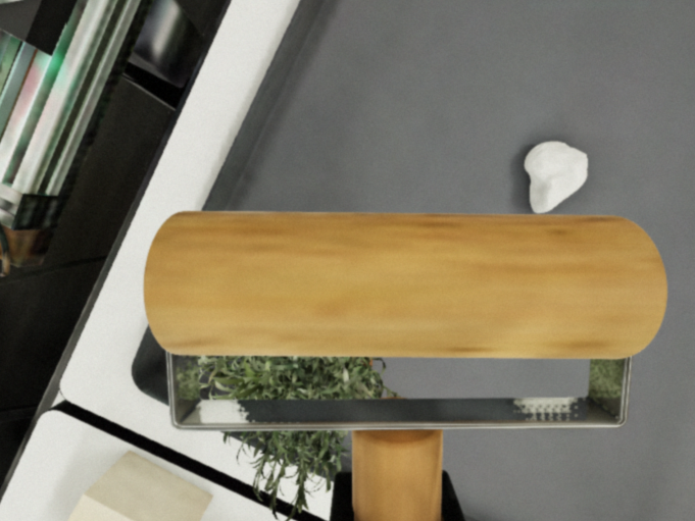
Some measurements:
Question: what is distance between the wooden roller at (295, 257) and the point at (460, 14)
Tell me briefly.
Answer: The distance from the wooden roller at (295, 257) to the point at (460, 14) is 33.3 cm.

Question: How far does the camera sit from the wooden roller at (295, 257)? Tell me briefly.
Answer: Measured from the camera, the wooden roller at (295, 257) is 7.7 cm away.

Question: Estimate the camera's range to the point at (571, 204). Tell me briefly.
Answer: The distance from the camera to the point at (571, 204) is 31.2 cm.

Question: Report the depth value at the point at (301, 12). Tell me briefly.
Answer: The distance between the lens and the point at (301, 12) is 29.0 cm.

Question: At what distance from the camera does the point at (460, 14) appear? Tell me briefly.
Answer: From the viewpoint of this photo, the point at (460, 14) is 30.0 cm away.

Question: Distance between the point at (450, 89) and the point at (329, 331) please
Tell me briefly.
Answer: Straight-line distance, the point at (450, 89) to the point at (329, 331): 30.3 cm.

